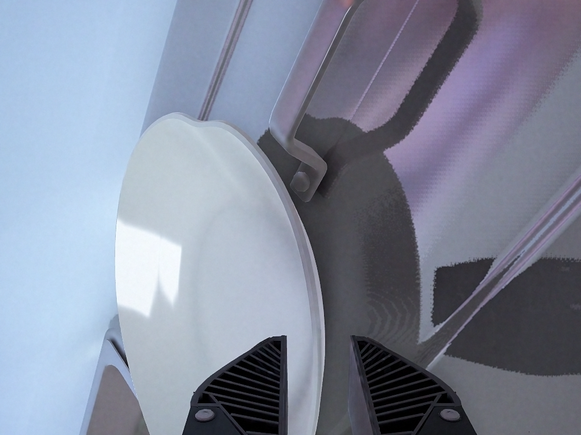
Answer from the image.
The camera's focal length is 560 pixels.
(1) I need the actual distance from the spot at pixel (x=422, y=231) to the spot at pixel (x=301, y=151), not the on-screen one. Roughly is fine.
Solution: approx. 2 inches
(2) How much is the distance from the spot at pixel (x=401, y=414) to the spot at pixel (x=251, y=245)? Roughly is fine.
Solution: approx. 5 inches
(3) Distance of the spot at pixel (x=410, y=188) from the lens? Roughly is fine.
Solution: approx. 8 inches
(4) i need the depth for the spot at pixel (x=251, y=245)
Roughly is fine.
Solution: approx. 10 inches
(5) What's the z-distance of the spot at pixel (x=328, y=39) from the camera? Roughly is fine.
Solution: approx. 6 inches
(6) Measure the spot at pixel (x=577, y=116) to the spot at pixel (x=410, y=188), straight line. Roughly is fine.
Solution: approx. 2 inches
(7) How far away does the spot at pixel (x=577, y=116) sit from the point where this was shot? Roughly is fine.
Solution: approx. 6 inches
(8) I'd like the distance from the camera to the spot at pixel (x=301, y=151). Roughly is fine.
Solution: approx. 8 inches
